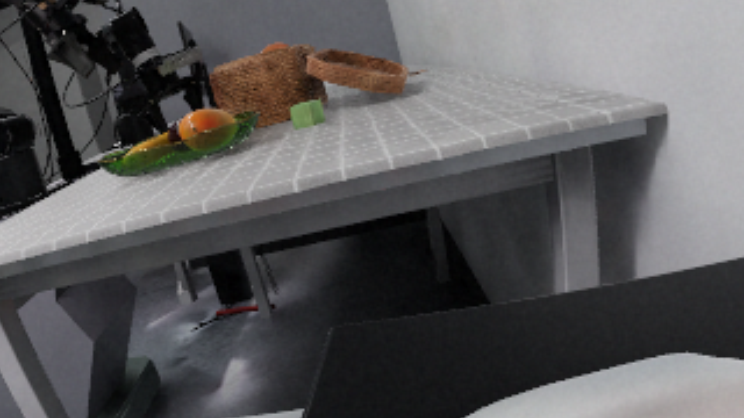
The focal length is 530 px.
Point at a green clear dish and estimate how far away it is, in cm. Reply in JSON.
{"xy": [145, 156], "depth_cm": 64.6}
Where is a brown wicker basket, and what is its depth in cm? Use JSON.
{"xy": [277, 77], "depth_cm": 86.7}
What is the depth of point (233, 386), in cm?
155.3
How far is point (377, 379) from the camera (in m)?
0.146
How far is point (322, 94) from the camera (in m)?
1.022
